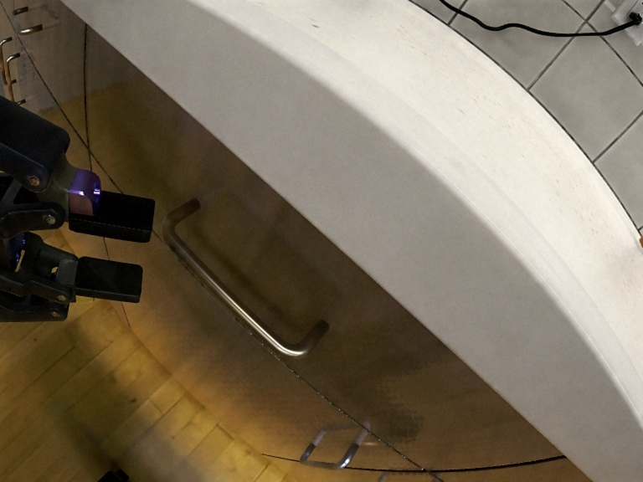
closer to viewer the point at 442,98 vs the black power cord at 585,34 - the point at 442,98
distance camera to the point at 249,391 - 12.9 inches
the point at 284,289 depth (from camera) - 6.8 inches
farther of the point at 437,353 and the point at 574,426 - the point at 437,353
